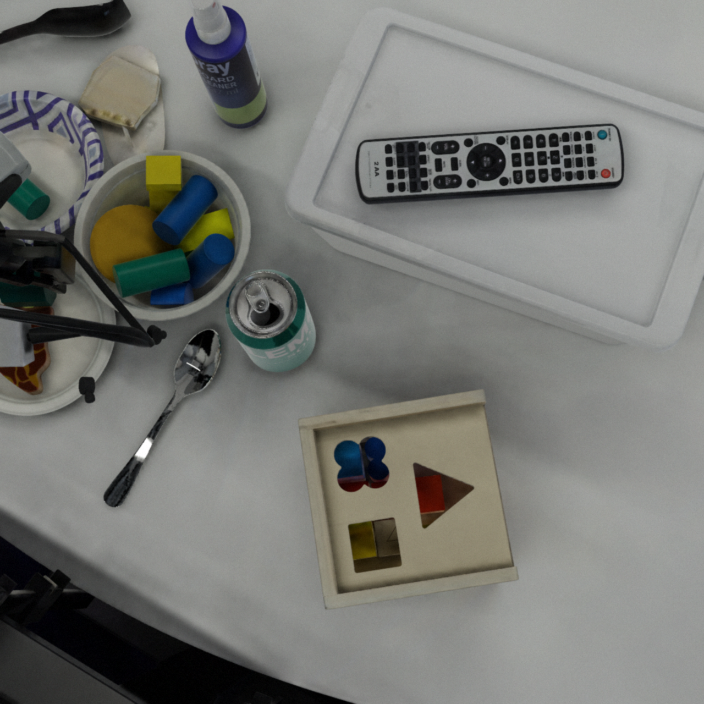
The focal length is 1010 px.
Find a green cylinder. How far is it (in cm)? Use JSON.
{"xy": [126, 282], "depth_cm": 85.3}
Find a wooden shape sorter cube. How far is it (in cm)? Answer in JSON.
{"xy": [485, 556], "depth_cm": 73.3}
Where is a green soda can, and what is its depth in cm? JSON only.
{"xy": [258, 300], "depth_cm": 79.5}
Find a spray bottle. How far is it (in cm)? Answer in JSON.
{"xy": [218, 70], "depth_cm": 83.7}
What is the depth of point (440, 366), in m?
0.897
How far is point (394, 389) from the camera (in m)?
0.895
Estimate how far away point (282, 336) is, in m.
0.794
